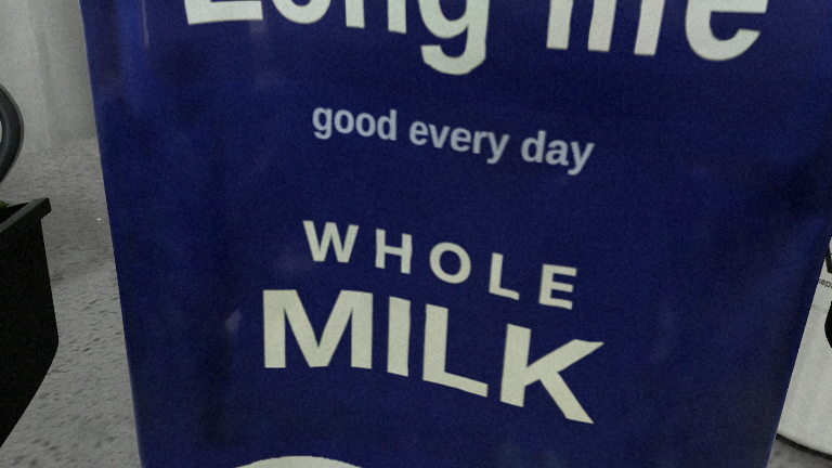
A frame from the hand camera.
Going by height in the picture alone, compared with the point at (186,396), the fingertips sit higher.
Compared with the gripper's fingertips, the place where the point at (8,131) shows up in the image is higher.
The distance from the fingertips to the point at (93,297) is 283 mm.
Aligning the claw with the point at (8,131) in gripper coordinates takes 166 mm left and 43 mm down.
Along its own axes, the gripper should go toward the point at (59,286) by 173 mm left and 127 mm down.
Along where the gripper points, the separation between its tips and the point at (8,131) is 189 mm.
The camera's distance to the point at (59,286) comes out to 340 mm.
